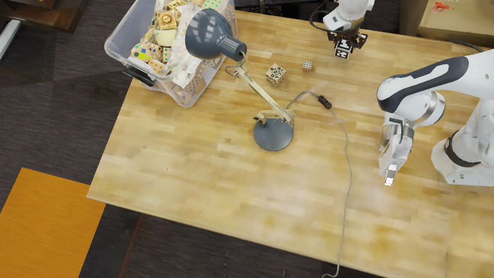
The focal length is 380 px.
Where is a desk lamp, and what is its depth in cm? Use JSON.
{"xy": [202, 43], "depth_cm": 107.1}
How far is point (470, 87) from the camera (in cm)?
80.9
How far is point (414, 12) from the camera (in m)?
1.639
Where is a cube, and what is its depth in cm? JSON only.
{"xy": [274, 73], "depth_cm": 142.2}
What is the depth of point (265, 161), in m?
1.369
